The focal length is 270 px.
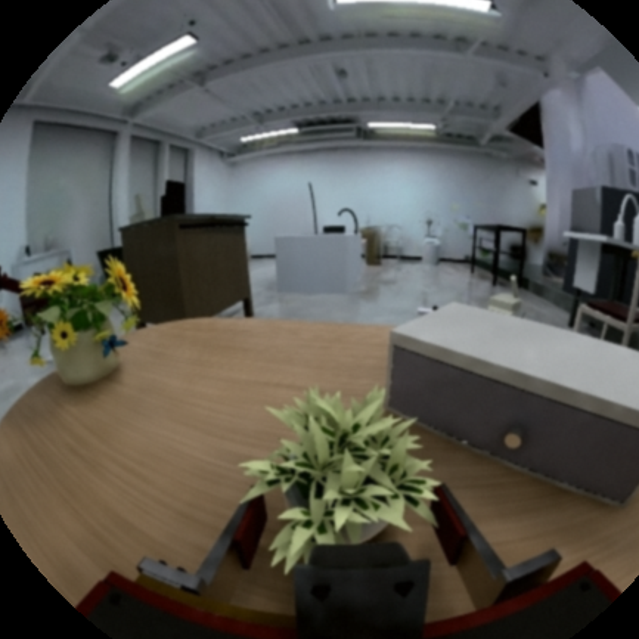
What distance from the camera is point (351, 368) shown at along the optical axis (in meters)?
0.325

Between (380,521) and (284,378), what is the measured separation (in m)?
0.215

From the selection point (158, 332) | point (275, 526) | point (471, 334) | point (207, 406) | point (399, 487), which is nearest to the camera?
point (399, 487)

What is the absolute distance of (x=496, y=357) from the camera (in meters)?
0.160

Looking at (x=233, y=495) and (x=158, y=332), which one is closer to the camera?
(x=233, y=495)

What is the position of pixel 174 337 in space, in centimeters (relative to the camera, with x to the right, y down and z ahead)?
(-25.7, 3.1, 43.4)

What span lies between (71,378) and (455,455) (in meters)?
0.450

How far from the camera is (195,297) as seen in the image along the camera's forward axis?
4.416 feet

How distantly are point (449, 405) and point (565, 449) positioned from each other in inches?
3.96

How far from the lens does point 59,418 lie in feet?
0.649

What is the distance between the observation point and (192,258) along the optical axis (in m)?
1.296

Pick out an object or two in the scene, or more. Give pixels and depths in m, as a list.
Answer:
- desktop storage box [561, 427]: 0.117 m
- small green plant [331, 483]: 0.104 m
- potted sunflower plant [76, 353]: 0.251 m

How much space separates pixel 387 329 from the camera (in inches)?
17.39

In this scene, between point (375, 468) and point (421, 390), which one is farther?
point (421, 390)

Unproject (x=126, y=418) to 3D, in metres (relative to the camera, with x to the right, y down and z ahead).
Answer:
(-0.204, 0.102, 0.221)

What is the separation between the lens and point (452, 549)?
7.9 cm

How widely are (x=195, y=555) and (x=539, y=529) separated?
213 mm

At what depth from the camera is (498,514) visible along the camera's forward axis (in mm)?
116
